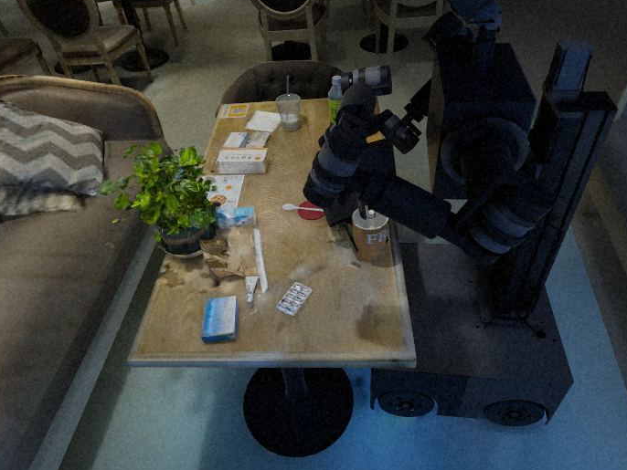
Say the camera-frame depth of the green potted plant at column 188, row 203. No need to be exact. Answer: 1.2 m
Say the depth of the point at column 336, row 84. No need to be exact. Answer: 1.5 m
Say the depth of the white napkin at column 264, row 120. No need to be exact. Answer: 1.7 m
